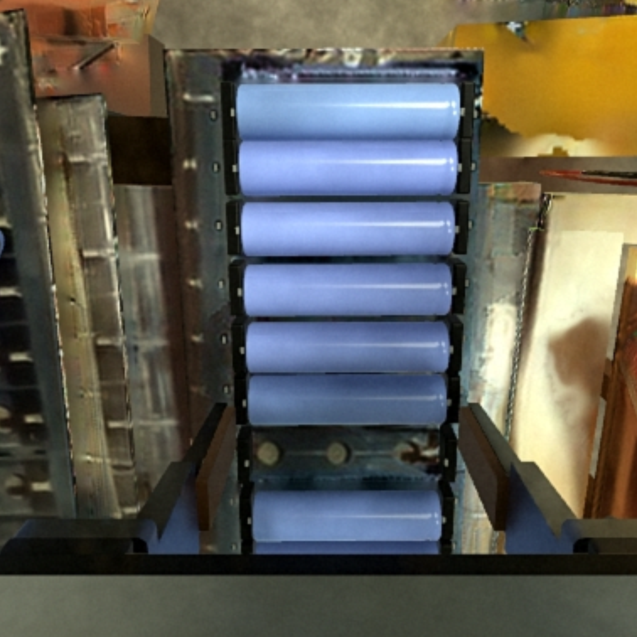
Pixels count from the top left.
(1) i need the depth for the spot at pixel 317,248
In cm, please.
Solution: 18.9
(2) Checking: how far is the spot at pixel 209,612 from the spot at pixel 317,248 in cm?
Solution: 11.9
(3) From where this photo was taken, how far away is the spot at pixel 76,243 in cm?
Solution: 23.4
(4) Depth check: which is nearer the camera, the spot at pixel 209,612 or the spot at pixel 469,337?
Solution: spot at pixel 209,612
